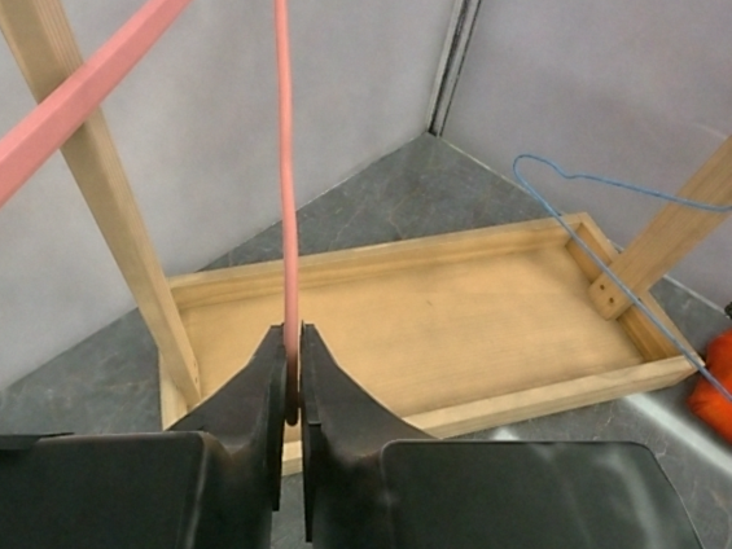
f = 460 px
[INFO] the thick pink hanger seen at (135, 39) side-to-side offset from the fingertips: 7.6 cm left
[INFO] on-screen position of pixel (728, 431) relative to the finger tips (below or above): below
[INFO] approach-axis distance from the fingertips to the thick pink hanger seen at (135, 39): 15.8 cm
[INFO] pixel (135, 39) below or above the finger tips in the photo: above
